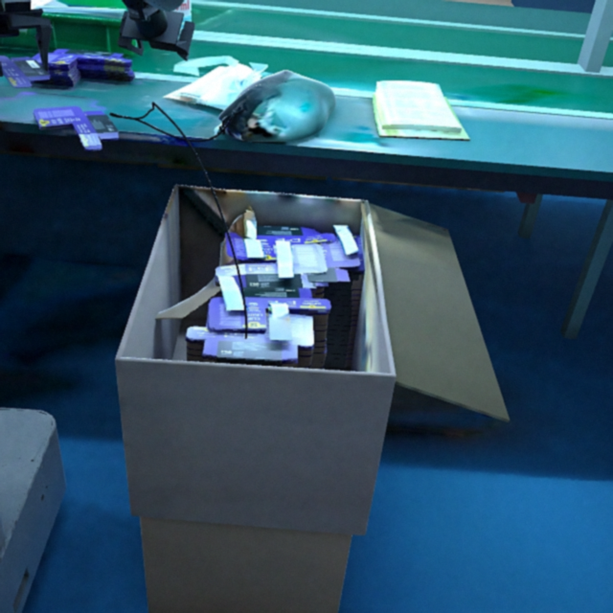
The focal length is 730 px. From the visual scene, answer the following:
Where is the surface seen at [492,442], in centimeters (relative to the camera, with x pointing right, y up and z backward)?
(47.8, -34.8, -186.8)

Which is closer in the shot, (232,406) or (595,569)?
(232,406)

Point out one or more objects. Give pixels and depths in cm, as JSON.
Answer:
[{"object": "carton", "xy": [424, 314], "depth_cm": 120.6}, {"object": "bag", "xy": [269, 113], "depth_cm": 141.9}, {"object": "flat purple box", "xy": [68, 116], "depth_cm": 144.3}]

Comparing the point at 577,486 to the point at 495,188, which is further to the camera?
the point at 577,486

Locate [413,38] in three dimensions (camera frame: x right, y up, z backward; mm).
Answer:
(314, 786, -2137)

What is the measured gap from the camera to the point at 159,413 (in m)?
1.070

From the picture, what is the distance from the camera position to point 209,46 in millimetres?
1928

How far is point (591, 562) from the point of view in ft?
5.227

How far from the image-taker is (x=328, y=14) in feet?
7.372

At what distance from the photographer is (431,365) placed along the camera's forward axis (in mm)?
1093

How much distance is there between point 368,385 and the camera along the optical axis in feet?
3.354

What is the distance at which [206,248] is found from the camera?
153.3 cm

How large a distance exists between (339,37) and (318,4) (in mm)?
338

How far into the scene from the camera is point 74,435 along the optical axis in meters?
1.777

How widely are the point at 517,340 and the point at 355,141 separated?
1.027m

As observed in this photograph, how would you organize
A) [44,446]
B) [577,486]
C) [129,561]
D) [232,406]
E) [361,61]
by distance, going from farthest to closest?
[361,61]
[577,486]
[129,561]
[44,446]
[232,406]

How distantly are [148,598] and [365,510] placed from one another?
1.603ft

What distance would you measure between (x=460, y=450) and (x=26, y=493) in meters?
1.034
